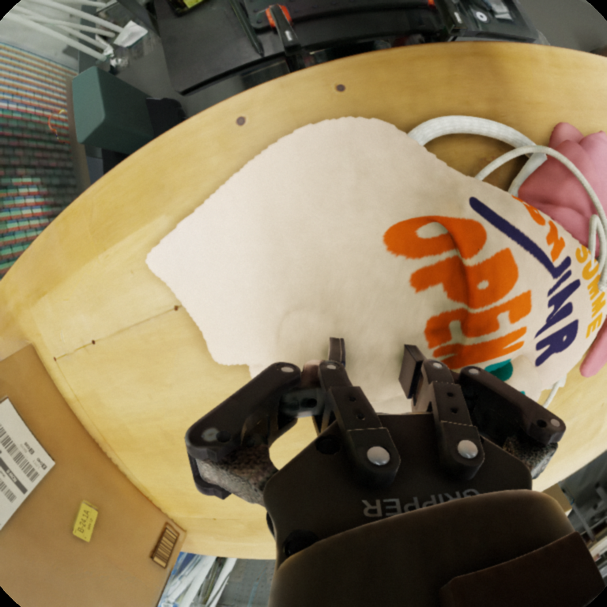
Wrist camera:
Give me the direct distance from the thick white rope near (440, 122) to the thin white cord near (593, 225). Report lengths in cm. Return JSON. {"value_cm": 12.6}
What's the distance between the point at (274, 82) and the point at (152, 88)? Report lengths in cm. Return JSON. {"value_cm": 125.9}
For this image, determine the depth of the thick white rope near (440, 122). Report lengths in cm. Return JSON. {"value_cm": 15.6}
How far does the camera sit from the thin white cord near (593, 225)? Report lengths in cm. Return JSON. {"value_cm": 10.9}
